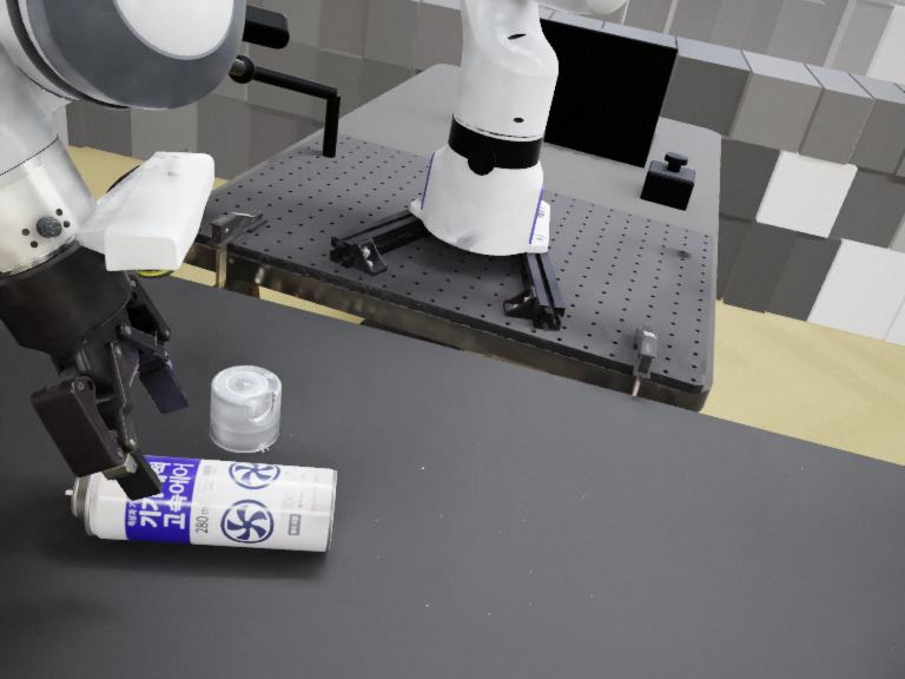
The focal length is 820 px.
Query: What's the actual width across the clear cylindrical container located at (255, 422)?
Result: 57 millimetres.
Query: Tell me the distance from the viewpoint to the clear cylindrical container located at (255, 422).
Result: 683 millimetres.
